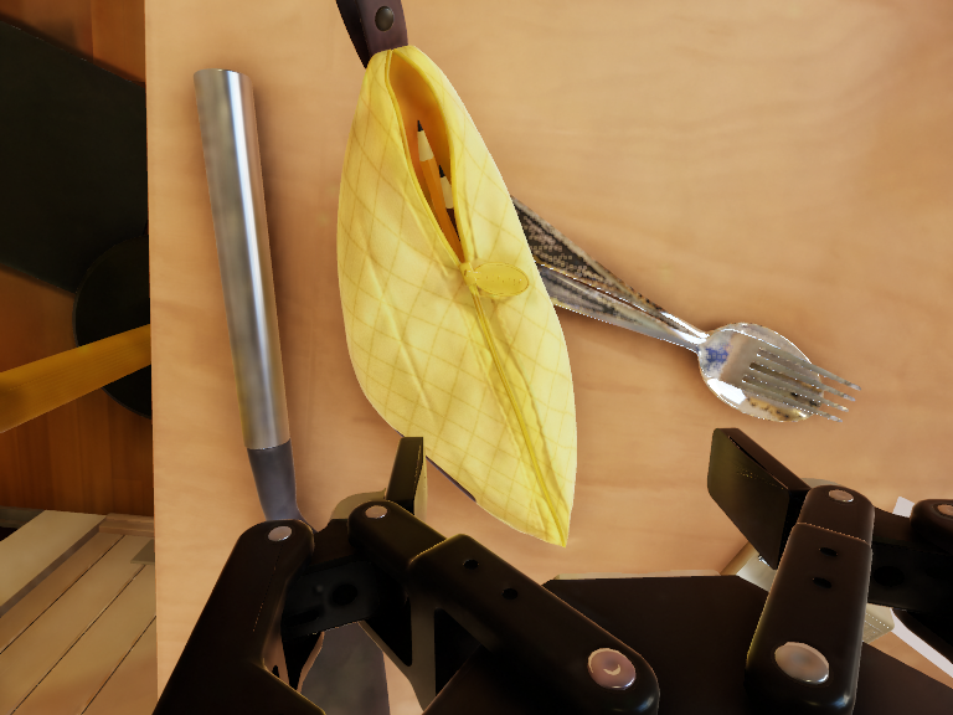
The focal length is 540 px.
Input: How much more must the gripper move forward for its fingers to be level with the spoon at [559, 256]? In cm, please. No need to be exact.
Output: about 10 cm
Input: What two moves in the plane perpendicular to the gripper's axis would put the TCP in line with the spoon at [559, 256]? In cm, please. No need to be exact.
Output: right 1 cm, up 5 cm
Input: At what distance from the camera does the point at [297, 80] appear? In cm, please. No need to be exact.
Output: about 23 cm
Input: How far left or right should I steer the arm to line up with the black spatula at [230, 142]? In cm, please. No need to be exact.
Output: left 12 cm
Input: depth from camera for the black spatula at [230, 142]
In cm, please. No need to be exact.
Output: about 21 cm
